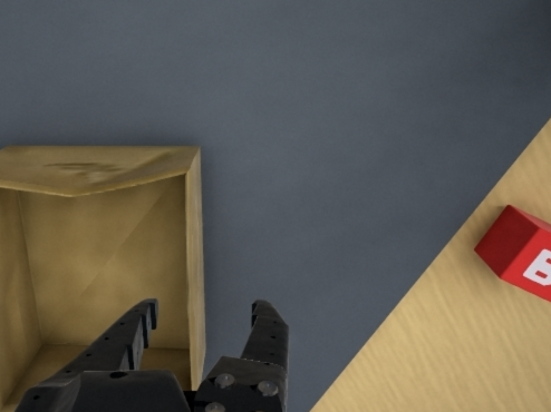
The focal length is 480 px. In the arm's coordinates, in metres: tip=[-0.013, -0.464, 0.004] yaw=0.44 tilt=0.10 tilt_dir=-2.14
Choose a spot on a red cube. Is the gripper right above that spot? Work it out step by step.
Red cube: at (545, 260)
Going straight down, the gripper lands at: (208, 228)
Error right in the picture ≈ 0.157 m
Error up in the picture ≈ 0.003 m
Picture right, in the arm's axes = (cos(yaw), sin(yaw)) = (cos(0.44), sin(0.44)) = (0.905, 0.426)
Picture up, in the arm's axes = (-sin(yaw), cos(yaw)) = (-0.426, 0.905)
Move = error right × picture right + error up × picture up = 0.157 × (0.905, 0.426) + 0.003 × (-0.426, 0.905) = (0.141, 0.070) m
New position = tip + move = (-0.013, -0.464) + (0.141, 0.070) = (0.128, -0.394) m
Distance to move = √(0.141² + 0.070²) = 0.157 m
Lined up (within 0.02 m)? 0.157 ≥ 0.02, so no
